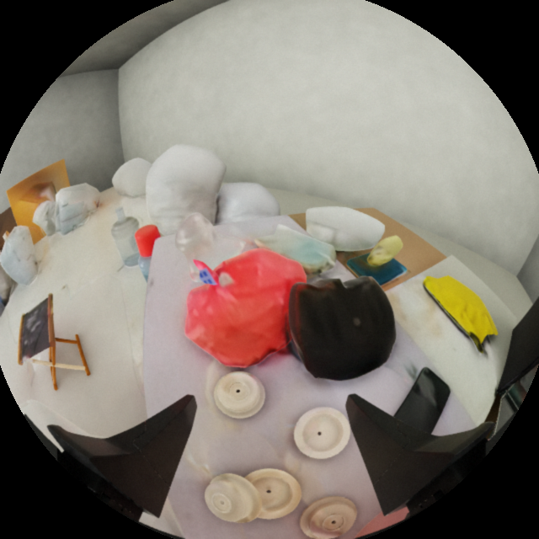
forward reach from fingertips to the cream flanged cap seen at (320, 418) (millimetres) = 101
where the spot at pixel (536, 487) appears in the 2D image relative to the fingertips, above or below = below
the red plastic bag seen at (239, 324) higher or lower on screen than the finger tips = higher
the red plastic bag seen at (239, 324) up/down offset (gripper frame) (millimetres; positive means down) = 26
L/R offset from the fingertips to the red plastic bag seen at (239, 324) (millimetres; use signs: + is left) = 46
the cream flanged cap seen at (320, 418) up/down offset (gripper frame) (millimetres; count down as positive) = 134
